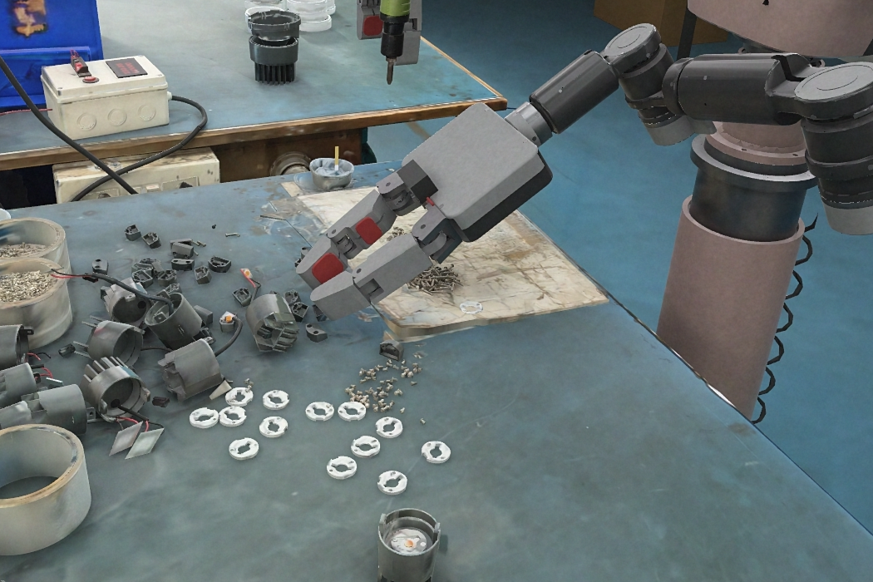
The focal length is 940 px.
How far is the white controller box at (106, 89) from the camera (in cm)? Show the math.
Physical size ≈ 17.8 cm
Opposite edges: (45, 99), (165, 80)
Size in pixels = √((165 − 45)² + (99 − 80)²) = 121 px
Distance from the camera = focal length × physical size / size in pixels = 940 × 17.8 / 121 = 138.3 cm
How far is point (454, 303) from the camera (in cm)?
102.2
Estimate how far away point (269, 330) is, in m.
0.93
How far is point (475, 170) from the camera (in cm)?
94.1
